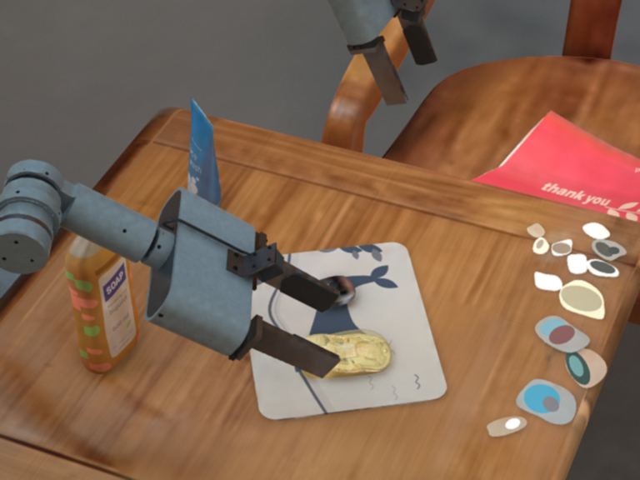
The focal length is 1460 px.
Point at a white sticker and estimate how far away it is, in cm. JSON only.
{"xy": [552, 280], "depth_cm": 176.2}
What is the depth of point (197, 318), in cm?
127.7
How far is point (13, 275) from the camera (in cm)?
210.9
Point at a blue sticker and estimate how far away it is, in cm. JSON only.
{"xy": [553, 396], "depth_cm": 162.3}
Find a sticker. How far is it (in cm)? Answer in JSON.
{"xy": [593, 302], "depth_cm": 173.3}
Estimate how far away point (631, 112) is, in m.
2.307
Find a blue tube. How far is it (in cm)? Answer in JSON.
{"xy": [204, 170], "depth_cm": 179.1}
